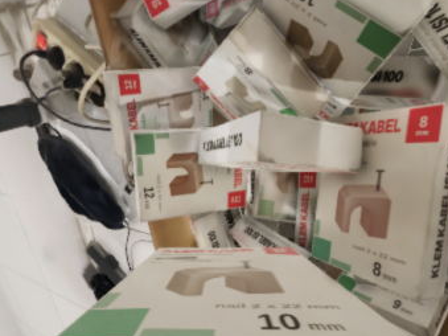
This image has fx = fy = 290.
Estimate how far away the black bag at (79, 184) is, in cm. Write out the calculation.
Real size ≈ 23.6 cm
Endpoints: (41, 136), (114, 229)
Size in the image = √((114 − 41)² + (229 − 136)²) = 118 px
Distance = focal length × real size ÷ size in the image = 290 × 23.6 ÷ 118 = 58.0 cm
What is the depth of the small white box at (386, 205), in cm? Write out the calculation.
Real size ≈ 9.0 cm
Endpoints: (375, 284), (400, 108)
Size in the image = √((400 − 375)² + (284 − 108)²) = 178 px
Distance = focal length × real size ÷ size in the image = 290 × 9.0 ÷ 178 = 14.7 cm
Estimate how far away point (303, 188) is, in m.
0.229
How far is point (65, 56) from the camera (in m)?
0.416
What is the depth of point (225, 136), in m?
0.170
